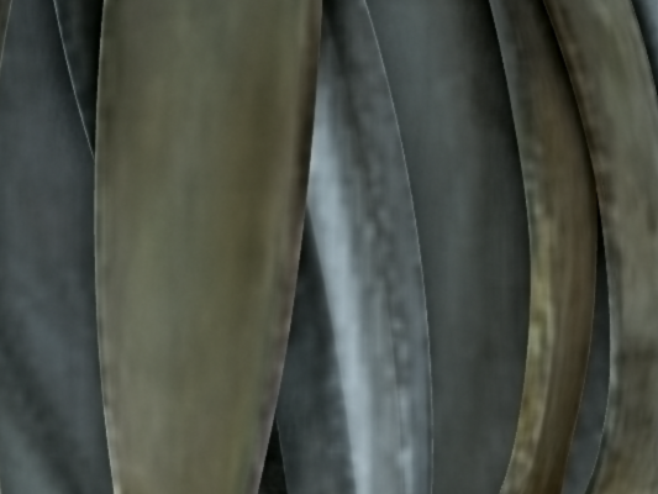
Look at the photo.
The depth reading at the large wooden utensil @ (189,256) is 4.7 centimetres.
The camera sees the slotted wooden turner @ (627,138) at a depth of 8.8 centimetres.
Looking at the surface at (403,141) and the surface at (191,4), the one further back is the surface at (403,141).
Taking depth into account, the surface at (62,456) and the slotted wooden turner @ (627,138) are 15.9 centimetres apart.
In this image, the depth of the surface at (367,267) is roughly 7.1 centimetres.
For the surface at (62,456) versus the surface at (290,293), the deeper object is the surface at (62,456).
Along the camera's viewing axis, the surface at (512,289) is 12.1 centimetres out.
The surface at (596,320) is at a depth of 13.1 centimetres.
